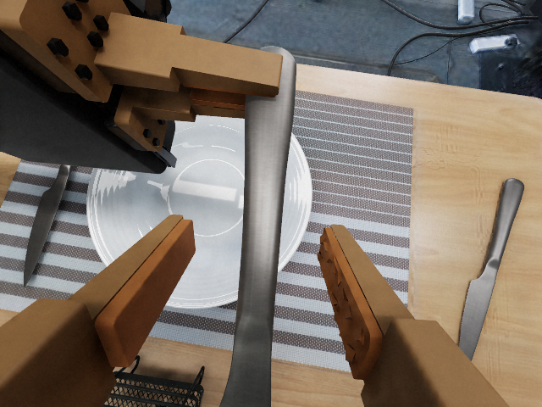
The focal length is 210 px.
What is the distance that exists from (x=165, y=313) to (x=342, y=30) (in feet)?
4.462

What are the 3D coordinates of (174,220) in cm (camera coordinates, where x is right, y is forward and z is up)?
(-2.8, 6.2, -0.5)

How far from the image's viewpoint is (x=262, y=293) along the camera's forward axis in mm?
64

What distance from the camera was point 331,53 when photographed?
1.019 m

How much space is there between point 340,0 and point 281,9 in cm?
31.4

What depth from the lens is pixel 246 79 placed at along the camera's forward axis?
0.234 ft

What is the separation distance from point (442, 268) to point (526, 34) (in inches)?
65.44

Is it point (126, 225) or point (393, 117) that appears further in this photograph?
point (393, 117)

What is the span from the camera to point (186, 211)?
0.224m

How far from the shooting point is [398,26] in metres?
1.058

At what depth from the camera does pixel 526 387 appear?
8.15 inches

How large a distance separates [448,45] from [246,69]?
59.22 inches

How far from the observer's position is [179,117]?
0.091 m

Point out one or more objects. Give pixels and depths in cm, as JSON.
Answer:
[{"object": "black wire cutlery basket", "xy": [140, 399], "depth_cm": 15.4}, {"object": "silver knife", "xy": [263, 153], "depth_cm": 7.4}]

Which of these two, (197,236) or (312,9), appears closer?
(197,236)

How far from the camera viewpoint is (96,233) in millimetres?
189

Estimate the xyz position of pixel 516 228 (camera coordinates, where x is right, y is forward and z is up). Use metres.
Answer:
(0.277, 0.238, -0.028)

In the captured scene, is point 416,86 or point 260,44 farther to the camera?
point 260,44
